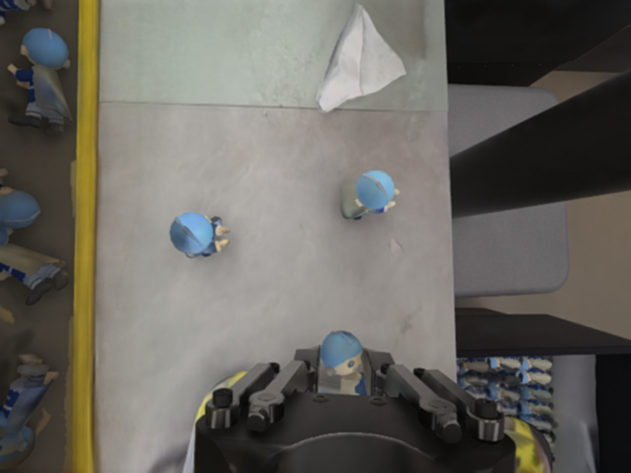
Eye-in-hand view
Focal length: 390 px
Prompt: Along the viewing direction, how far away is the figurine at x=44, y=49? Give it in cm. No need to be exact.
Response: 24

Prompt: Depth check: is the spot at pixel x=402, y=400 in front of the white tissue at x=366, y=59 from the camera's point of view? Return a boolean.
Response: True

Prompt: Which is further into the scene, the spot at pixel x=19, y=349 or the spot at pixel x=489, y=236?
Response: spot at pixel x=489, y=236

Prompt: The spot at pixel x=572, y=414 — depth? Give it in cm. No need to be exact.
Response: 71

Prompt: how much further is the spot at pixel x=562, y=179 than the spot at pixel x=14, y=55 from the cam
Give it in cm. No need to be exact.
Response: 22

Prompt: Is the spot at pixel x=2, y=150 in excess of 20 cm from the lens? Return a boolean.
Response: True

Prompt: The spot at pixel x=489, y=236 from the figurine at x=44, y=49, distance? Give it in cm. No need to be exact.
Response: 83

